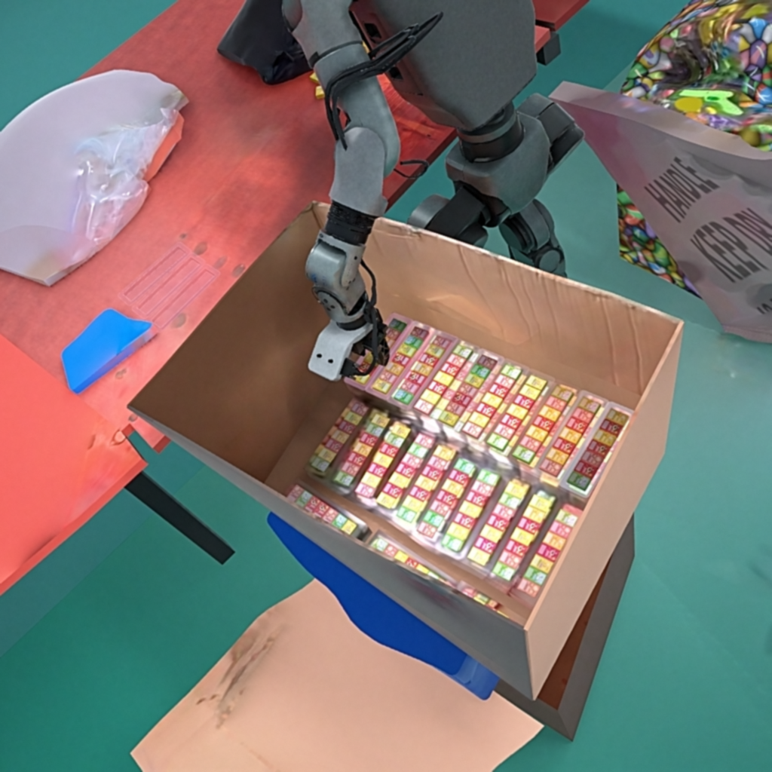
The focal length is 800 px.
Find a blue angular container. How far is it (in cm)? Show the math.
Pixel: (82, 370)
Opposite edges: (65, 373), (133, 319)
Apparent size = sqrt((133 - 65)^2 + (373 - 319)^2) = 87 px
Physical size: about 13.3 cm
Distance from the camera = focal length * physical size / apparent size = 800 * 13.3 / 87 = 122.3 cm
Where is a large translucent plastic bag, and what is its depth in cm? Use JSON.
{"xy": [95, 150], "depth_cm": 139.8}
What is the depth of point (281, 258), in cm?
108.6
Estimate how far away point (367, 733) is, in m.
1.197
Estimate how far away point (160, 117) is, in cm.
153.1
